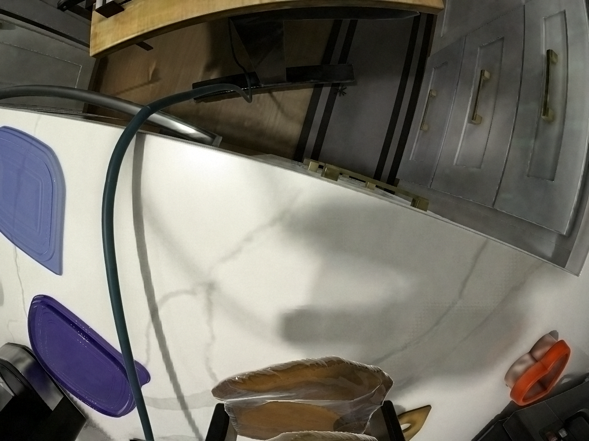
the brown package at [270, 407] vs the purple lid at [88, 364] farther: The purple lid.
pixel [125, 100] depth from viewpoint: 239 mm.
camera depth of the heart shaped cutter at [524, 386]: 190 mm.
